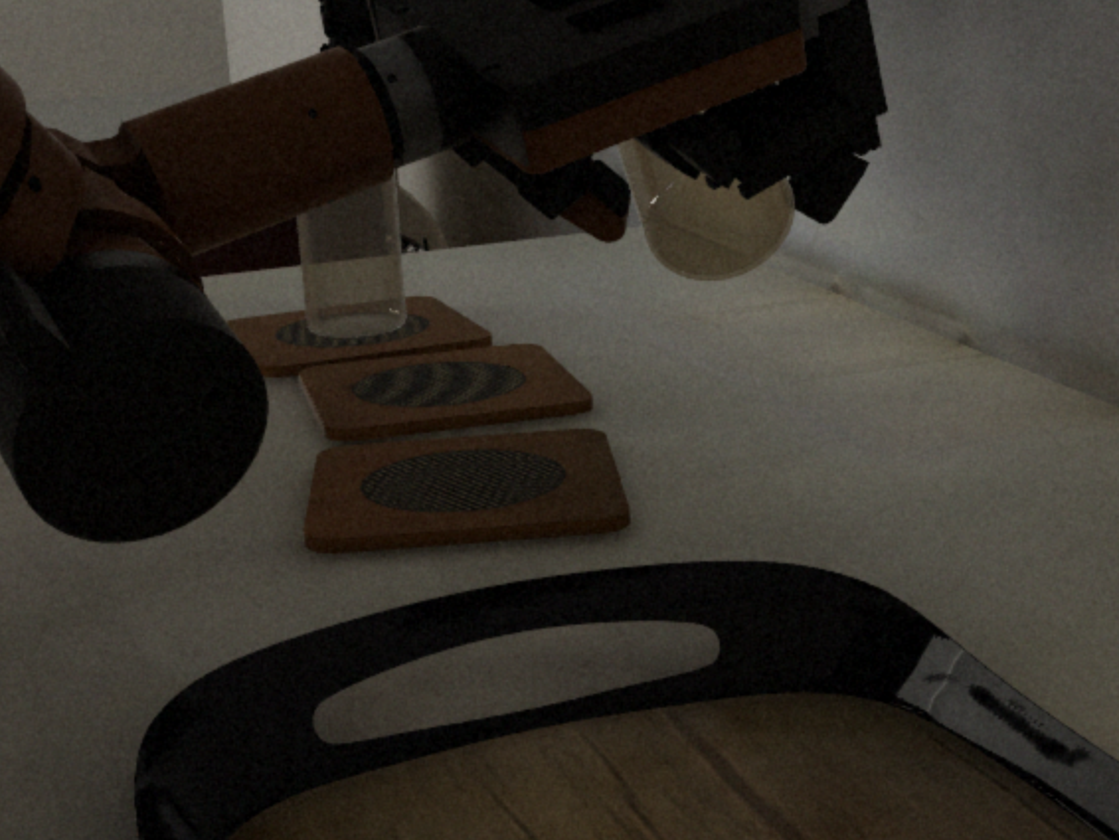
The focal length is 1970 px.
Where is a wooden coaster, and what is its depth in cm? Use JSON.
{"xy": [451, 499], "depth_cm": 93.3}
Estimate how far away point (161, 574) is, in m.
0.88
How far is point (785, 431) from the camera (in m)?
1.04
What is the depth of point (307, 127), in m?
0.68
